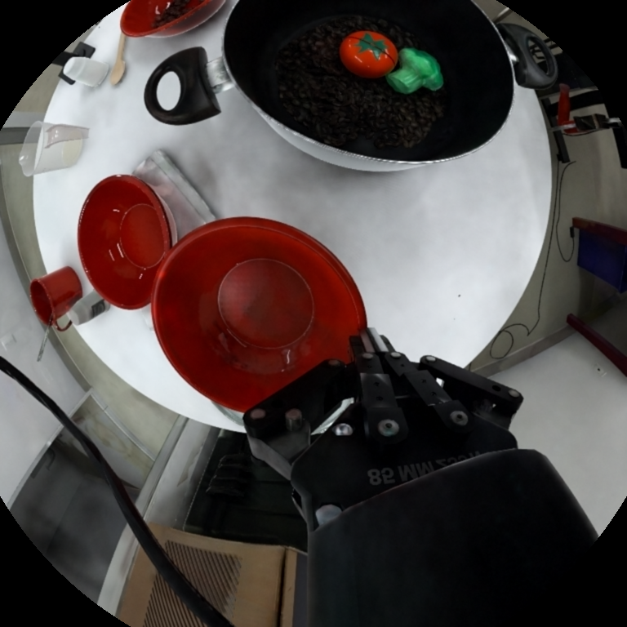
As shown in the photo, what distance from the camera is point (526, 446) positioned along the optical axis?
0.717 meters

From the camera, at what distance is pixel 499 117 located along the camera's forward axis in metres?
0.122

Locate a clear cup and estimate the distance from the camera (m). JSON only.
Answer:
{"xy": [75, 159], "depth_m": 0.204}

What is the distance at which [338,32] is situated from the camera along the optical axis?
0.148 m

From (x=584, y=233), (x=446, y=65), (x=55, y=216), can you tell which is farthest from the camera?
(x=584, y=233)

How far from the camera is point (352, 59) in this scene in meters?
0.149

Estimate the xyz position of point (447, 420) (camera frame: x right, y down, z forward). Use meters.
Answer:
(0.044, 0.035, 0.068)

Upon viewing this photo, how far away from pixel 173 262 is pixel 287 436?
133 millimetres

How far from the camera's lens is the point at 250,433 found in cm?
7.9

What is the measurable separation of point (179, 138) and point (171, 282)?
0.204 metres

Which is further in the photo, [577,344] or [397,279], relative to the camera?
[577,344]

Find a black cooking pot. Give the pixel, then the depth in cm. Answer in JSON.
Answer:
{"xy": [251, 60], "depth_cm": 15.2}

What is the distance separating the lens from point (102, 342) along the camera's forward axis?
35.7cm

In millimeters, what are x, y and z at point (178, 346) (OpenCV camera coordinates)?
(-114, 28, 188)

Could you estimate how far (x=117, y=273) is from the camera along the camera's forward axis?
0.266m

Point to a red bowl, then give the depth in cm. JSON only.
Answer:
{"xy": [134, 224], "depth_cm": 25.4}

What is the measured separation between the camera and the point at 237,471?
1.622 feet

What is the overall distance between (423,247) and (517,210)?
0.158 m

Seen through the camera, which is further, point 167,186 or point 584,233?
point 584,233

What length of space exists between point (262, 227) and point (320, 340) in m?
0.113
